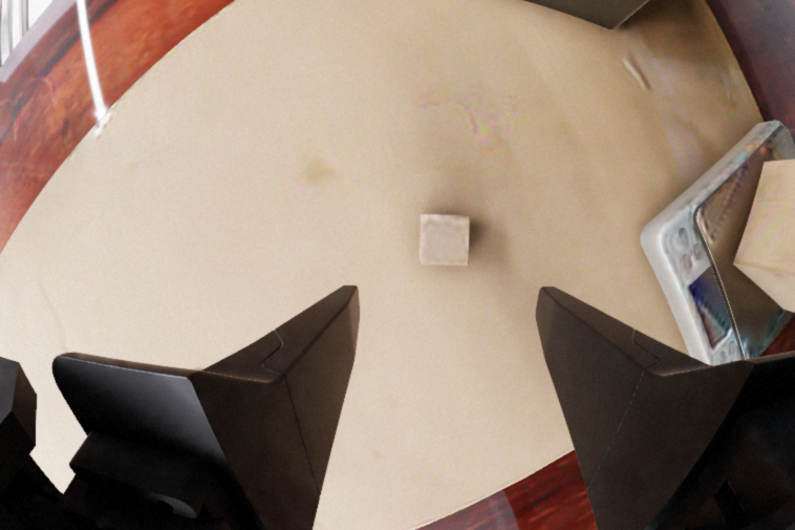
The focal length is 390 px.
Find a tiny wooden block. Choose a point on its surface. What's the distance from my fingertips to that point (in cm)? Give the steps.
Where the fingertips would meet: at (449, 303), depth ≈ 11.2 cm
Tiny wooden block: at (436, 247), depth ≈ 14.6 cm
Ahead = object depth - fingertip depth = 14.6 - 11.2 = 3.4 cm
Right of the fingertips ≈ -0.2 cm
Down from the fingertips ≈ -1.8 cm
Distance = √(ahead² + right² + down²) = √(3.4² + (-0.2)² + (-1.8)²) = 3.9 cm
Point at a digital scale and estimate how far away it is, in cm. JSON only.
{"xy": [711, 292], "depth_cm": 15.3}
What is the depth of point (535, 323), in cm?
17.2
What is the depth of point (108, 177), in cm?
15.7
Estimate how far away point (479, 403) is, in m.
0.178
